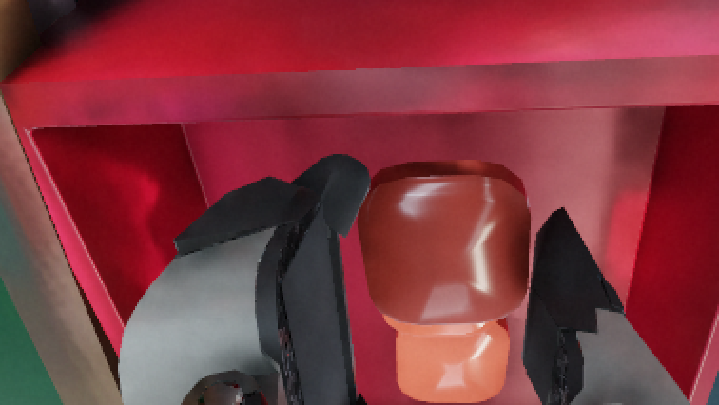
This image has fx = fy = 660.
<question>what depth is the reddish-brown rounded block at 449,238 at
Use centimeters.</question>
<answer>approx. 12.2 centimeters</answer>
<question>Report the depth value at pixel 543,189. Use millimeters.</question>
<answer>approx. 160 millimeters</answer>
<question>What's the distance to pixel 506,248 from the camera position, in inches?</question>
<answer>approx. 4.8 inches</answer>
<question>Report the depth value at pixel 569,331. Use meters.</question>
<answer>approx. 0.102 meters</answer>
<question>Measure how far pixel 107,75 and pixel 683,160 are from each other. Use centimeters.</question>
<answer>approx. 11.0 centimeters</answer>
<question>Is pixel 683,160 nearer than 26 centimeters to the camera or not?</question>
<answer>yep</answer>
